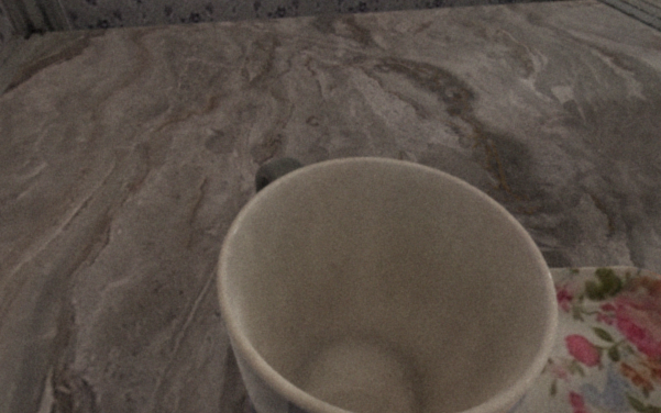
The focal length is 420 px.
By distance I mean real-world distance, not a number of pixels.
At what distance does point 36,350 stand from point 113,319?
0.034 m

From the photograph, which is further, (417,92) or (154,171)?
(417,92)

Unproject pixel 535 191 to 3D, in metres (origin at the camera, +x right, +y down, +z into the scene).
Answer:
(0.138, -0.010, 0.285)

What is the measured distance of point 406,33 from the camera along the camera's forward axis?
476mm

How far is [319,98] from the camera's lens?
36.6 centimetres

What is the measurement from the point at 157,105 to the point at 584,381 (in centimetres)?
34.7

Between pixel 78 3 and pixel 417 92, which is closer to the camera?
pixel 417 92

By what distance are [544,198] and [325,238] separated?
7.69 inches

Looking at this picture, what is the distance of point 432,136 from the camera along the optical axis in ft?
1.077

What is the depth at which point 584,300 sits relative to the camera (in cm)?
21.7

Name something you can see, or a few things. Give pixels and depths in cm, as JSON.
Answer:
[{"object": "grey mug", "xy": [433, 333], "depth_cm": 16.0}]

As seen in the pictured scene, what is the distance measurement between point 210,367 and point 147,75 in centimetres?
30.4

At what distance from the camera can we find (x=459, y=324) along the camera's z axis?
14.5cm

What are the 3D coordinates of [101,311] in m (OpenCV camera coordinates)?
(-0.116, 0.053, 0.209)

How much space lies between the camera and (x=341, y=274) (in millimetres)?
164

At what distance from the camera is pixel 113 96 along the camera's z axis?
0.360 m

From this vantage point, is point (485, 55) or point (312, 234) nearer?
point (312, 234)

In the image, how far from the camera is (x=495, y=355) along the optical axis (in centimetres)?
11.9
